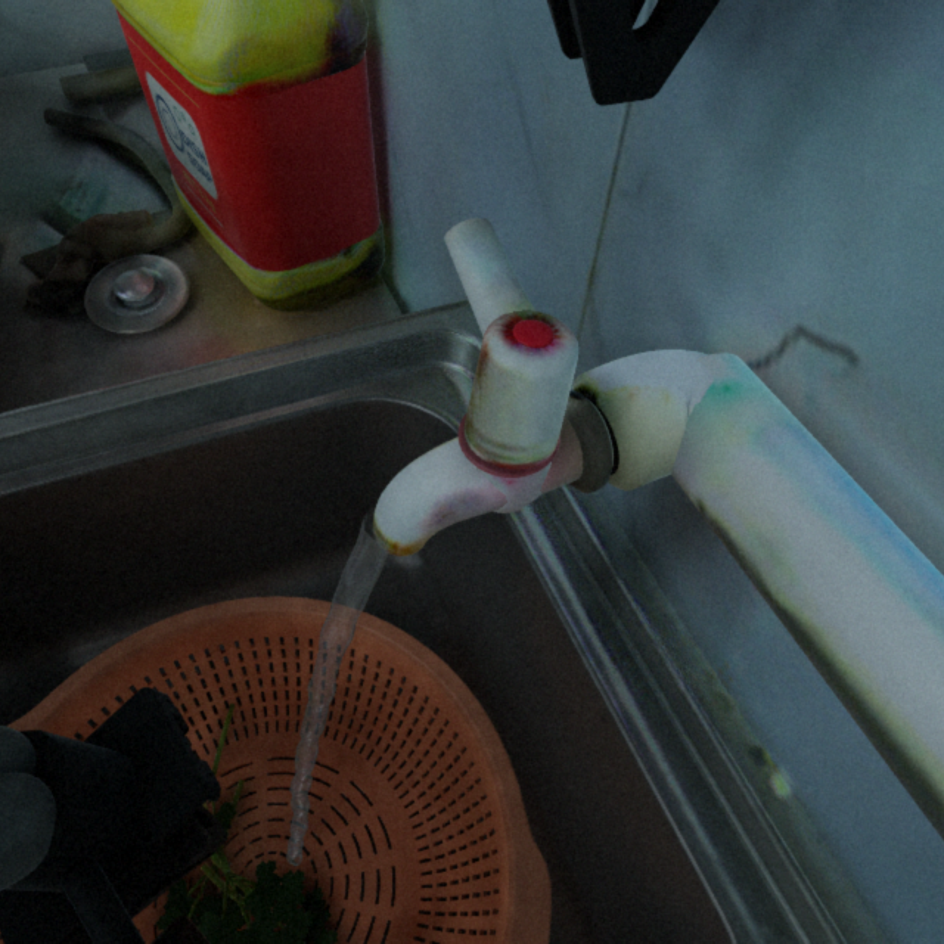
> Teleop here, how wide is the steel sink stopper seen at (151, 282) so I can set the jaws?
Approximately 0.088 meters.
> Tell me how far into the scene the peach plastic colander seen at (219, 624) sits, measured from the camera.
It's roughly 0.444 meters from the lens.
